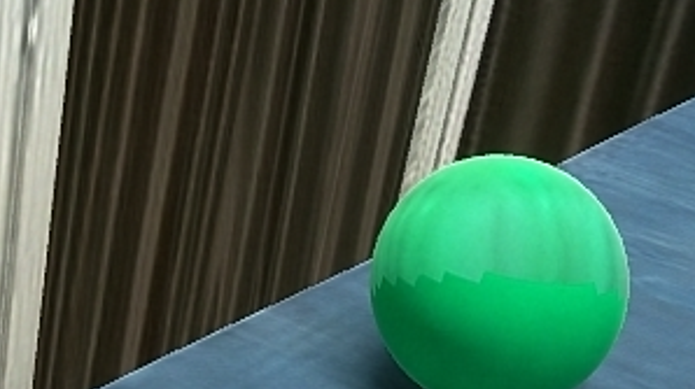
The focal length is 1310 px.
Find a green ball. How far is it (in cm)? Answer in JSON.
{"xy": [514, 257], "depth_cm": 29.2}
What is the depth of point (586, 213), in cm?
30.3
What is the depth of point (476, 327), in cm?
29.4
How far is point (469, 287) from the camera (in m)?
0.293
